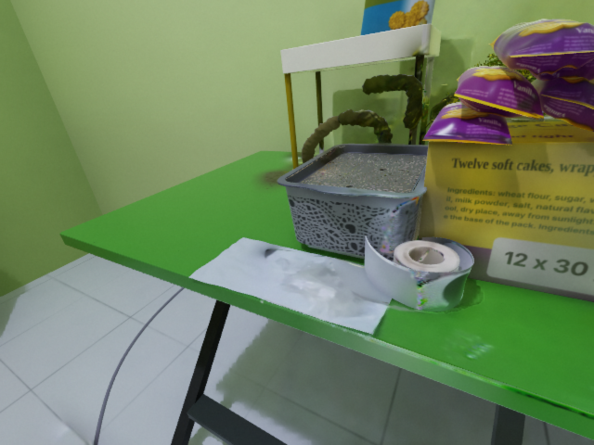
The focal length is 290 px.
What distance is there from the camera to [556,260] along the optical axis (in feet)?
0.945

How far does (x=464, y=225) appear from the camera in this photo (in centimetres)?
31.4

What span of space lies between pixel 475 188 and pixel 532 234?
0.071 metres

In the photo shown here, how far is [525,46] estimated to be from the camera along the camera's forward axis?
229 millimetres

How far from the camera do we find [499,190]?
0.285 m

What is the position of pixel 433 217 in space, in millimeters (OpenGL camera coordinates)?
(155, 6, -325)

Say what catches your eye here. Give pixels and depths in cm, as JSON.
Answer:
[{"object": "wrapped cake", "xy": [498, 86], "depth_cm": 25.3}, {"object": "grey basket", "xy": [334, 167], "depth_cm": 46.8}, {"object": "white sheet", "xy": [256, 273], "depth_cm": 37.7}, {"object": "curved segmented tube", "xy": [385, 133], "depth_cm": 60.1}, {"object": "small shelf rack", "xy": [314, 59], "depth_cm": 61.4}, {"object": "white paper roll", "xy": [419, 264], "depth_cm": 29.0}]

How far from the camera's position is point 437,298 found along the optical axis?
0.930ft

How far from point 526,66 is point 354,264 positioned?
259 mm

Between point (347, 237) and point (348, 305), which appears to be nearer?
point (348, 305)

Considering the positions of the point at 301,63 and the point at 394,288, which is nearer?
the point at 394,288

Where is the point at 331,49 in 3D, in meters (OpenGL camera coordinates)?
(0.072, 0.356, -0.588)

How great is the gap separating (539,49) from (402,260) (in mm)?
205

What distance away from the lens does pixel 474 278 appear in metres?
0.333

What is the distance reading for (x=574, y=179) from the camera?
0.256 metres

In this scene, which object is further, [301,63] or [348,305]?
[301,63]

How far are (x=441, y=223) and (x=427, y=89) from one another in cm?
51.0

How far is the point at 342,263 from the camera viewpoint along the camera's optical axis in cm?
37.9
